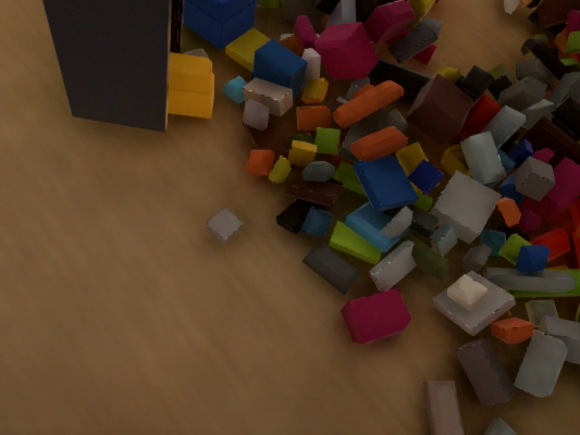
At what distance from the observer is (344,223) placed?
0.475 ft

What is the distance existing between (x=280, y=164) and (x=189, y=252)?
38 mm

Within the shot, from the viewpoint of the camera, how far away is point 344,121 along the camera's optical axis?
15.5 cm

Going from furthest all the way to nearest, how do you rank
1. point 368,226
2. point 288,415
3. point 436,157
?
point 436,157, point 368,226, point 288,415

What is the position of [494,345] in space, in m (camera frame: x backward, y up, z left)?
(-0.139, -0.038, -0.061)

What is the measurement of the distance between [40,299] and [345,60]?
12.0 cm

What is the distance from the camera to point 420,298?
14.3 centimetres

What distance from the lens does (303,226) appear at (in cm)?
14.2

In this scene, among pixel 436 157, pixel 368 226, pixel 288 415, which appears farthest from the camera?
pixel 436 157

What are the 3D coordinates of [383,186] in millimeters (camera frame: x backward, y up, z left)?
(-138, 9, -28)

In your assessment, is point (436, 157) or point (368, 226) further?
point (436, 157)

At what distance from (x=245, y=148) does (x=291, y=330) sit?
0.064 metres

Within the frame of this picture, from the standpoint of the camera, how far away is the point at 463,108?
0.152 meters

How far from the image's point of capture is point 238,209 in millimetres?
148

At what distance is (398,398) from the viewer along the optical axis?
0.417 feet

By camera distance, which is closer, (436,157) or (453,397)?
(453,397)

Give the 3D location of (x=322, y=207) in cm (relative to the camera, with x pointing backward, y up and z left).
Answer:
(-14.9, 0.3, -1.0)

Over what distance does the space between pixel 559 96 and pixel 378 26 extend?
0.243 feet

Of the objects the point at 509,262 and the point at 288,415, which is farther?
the point at 509,262

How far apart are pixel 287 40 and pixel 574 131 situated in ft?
0.352

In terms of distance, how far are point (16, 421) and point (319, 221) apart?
92 millimetres

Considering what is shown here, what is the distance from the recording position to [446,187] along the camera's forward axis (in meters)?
0.149

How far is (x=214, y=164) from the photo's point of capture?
6.09 inches
